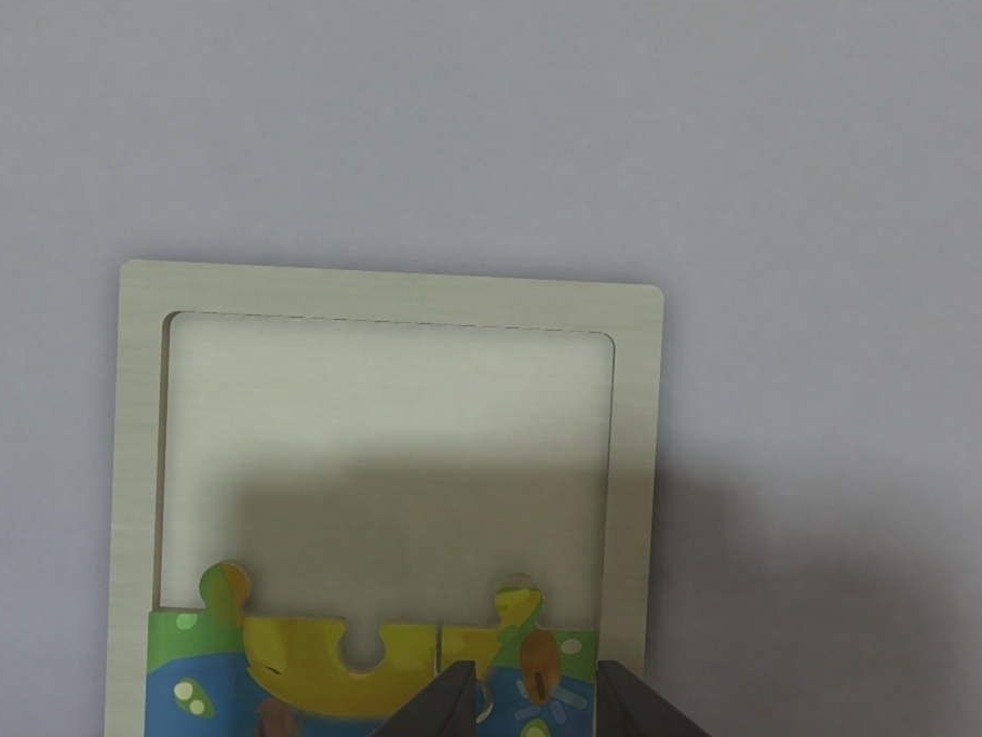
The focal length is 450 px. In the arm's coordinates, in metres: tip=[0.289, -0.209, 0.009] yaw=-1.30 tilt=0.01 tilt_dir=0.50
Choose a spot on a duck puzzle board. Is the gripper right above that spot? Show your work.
Duck puzzle board: pixel (532, 446)
Where the gripper would land: (534, 599)
Offset right in the image ≈ 0.000 m
Offset up in the image ≈ 0.030 m
Image right, in the arm's axes = (cos(yaw), sin(yaw)) = (cos(-1.30), sin(-1.30)) = (0.267, -0.964)
Image up, in the arm's axes = (-sin(yaw), cos(yaw)) = (0.964, 0.267)
Move = offset right × image right + offset up × image up = 0.000 × (0.267, -0.964) + 0.030 × (0.964, 0.267) = (0.029, 0.008) m
New position = tip + move = (0.289, -0.209) + (0.029, 0.008) = (0.318, -0.201) m
Length of the move = √(0.029² + 0.008²) = 0.030 m
Lined up (within 0.02 m)? 0.030 ≥ 0.02, so no
